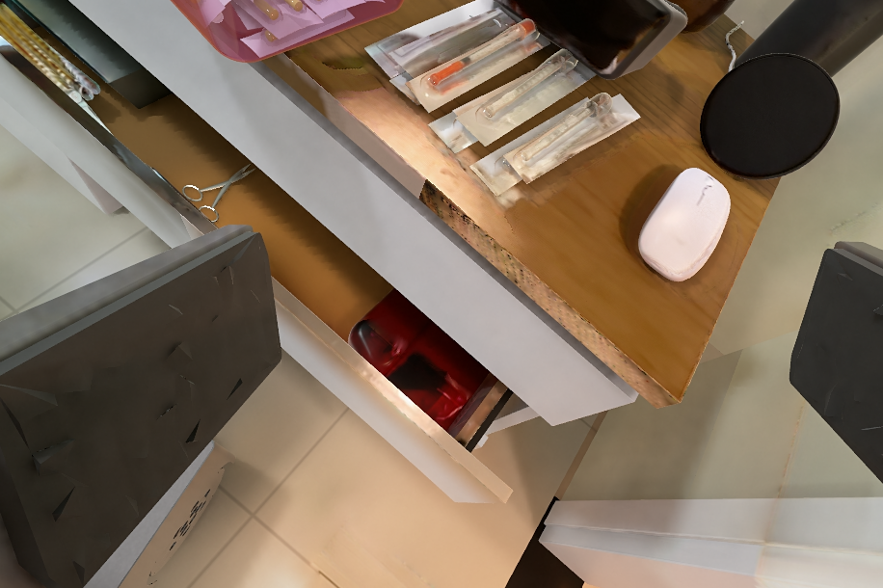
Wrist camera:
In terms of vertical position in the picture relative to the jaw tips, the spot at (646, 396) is further down.
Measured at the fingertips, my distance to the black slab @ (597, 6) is 34.9 centimetres.
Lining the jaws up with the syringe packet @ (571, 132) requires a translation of 3.7 centimetres to the right and 0.3 centimetres up.
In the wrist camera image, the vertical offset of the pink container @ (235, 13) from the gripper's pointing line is 7.3 centimetres up.
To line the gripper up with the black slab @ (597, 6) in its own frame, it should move 5.4 centimetres to the right and 9.0 centimetres up.
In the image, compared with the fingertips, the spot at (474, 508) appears lower.
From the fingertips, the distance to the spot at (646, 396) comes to 28.6 centimetres.
